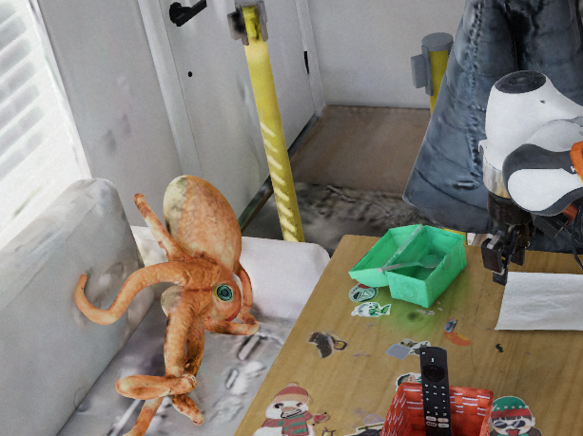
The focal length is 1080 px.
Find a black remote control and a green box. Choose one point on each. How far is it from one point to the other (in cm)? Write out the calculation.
Black remote control: at (430, 382), depth ≈ 147.9 cm
Green box: at (425, 237), depth ≈ 186.8 cm
Gap across the image ≈ 18.6 cm
Depth gap = 186.8 - 147.9 = 38.9 cm
Straight-line distance = √(gap across the image² + depth gap²) = √(18.6² + 38.9²) = 43.1 cm
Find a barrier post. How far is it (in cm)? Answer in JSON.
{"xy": [254, 44], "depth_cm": 295.4}
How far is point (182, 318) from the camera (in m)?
2.45
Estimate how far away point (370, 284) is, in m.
1.84
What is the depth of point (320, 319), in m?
1.80
